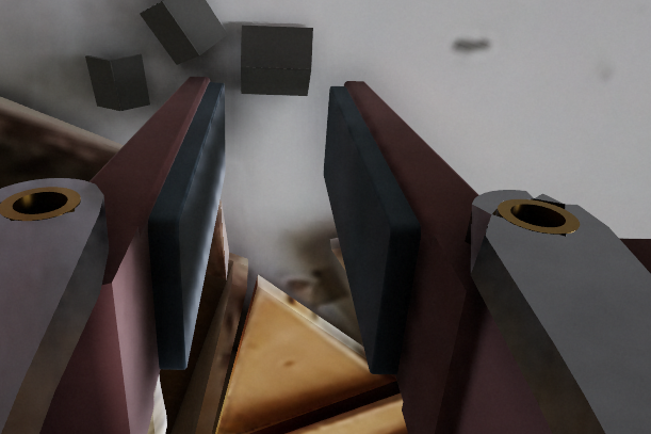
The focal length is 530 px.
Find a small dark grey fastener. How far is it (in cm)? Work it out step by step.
Position in the image: (270, 53)
Edges: (240, 59), (311, 61)
Size in the image = √((311 − 240)² + (61 − 59)²) = 71 px
Actual size ≈ 1.4 cm
Distance from the camera = focal length × actual size / size in the image = 530 × 1.4 / 71 = 10.5 cm
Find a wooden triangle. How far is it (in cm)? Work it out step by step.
Position in the image: (283, 384)
Edges: (234, 360), (360, 394)
Size in the image = √((360 − 234)² + (394 − 360)²) = 131 px
Actual size ≈ 4.0 cm
Distance from the camera = focal length × actual size / size in the image = 530 × 4.0 / 131 = 16.2 cm
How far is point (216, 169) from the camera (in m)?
0.092
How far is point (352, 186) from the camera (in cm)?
7.6
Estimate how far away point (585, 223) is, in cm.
4.1
